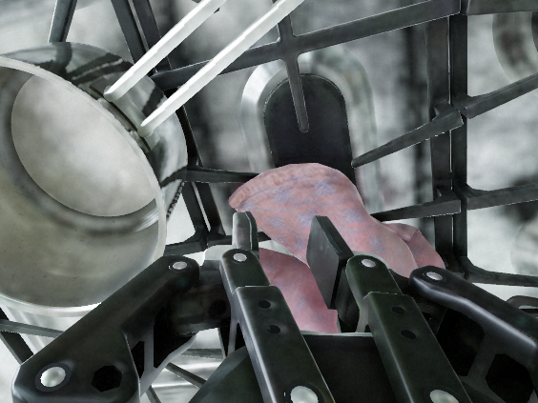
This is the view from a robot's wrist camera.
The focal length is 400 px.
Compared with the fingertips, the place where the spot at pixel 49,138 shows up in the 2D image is higher.
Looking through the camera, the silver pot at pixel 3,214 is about 0.316 m away.
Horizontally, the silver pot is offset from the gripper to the left.
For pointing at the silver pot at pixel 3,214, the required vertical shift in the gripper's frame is down.
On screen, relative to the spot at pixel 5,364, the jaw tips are higher.
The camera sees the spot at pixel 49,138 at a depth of 0.318 m.
